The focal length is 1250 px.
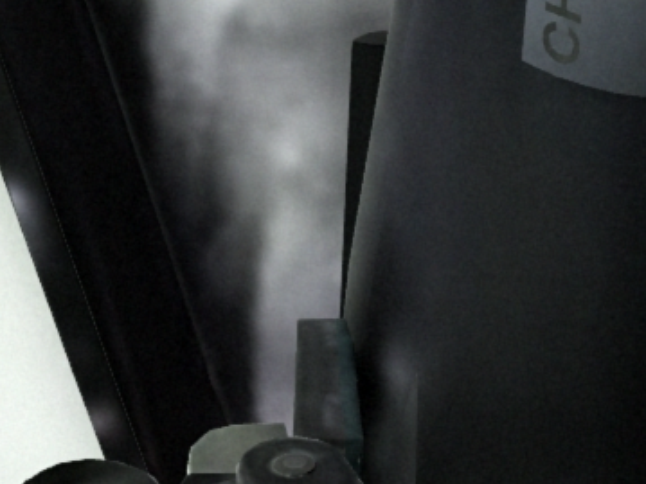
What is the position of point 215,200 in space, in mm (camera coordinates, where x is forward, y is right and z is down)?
(215, -19, -7)

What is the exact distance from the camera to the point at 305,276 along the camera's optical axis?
8.54 inches

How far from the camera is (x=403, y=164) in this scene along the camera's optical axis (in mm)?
146

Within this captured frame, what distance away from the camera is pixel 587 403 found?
14.9 cm

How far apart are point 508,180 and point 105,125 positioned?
3.43 inches

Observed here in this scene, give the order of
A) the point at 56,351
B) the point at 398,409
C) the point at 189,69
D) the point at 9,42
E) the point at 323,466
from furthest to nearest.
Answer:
1. the point at 56,351
2. the point at 189,69
3. the point at 9,42
4. the point at 398,409
5. the point at 323,466

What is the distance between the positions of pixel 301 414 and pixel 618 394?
3.8 centimetres

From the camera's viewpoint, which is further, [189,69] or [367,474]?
[189,69]

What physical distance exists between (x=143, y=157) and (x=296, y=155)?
0.087 ft

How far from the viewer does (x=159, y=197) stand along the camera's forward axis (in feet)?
0.706

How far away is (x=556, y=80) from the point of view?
0.454ft

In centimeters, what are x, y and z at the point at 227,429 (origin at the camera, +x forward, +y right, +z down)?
(14.2, -1.1, 2.1)

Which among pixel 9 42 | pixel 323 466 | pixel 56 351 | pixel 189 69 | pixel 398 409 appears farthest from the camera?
pixel 56 351

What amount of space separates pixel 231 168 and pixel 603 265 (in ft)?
0.276

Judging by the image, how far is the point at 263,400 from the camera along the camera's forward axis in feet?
0.745

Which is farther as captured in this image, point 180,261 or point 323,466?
point 180,261

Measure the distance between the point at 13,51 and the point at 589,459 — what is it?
103 mm

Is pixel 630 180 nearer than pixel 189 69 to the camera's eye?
Yes

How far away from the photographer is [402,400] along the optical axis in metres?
0.151

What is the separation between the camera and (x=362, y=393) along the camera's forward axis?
15.5 centimetres

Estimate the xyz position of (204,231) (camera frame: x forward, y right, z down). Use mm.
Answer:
(217, -21, -2)

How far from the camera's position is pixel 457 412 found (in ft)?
0.488
